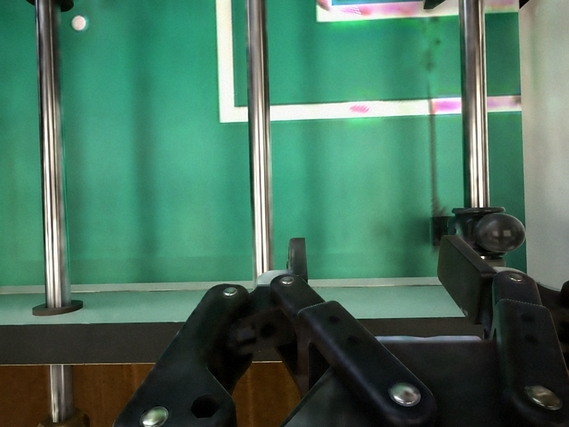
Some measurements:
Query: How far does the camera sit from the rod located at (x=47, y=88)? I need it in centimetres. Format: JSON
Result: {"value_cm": 25.5}
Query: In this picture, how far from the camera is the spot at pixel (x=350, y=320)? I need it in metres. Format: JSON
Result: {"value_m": 0.093}
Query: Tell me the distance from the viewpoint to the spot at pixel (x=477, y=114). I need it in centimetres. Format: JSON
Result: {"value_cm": 24.3}
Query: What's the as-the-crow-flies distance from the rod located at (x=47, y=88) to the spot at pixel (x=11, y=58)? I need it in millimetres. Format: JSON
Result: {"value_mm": 137}
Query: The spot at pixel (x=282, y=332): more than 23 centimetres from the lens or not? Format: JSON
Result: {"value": false}
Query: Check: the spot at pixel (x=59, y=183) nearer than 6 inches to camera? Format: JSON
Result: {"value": false}
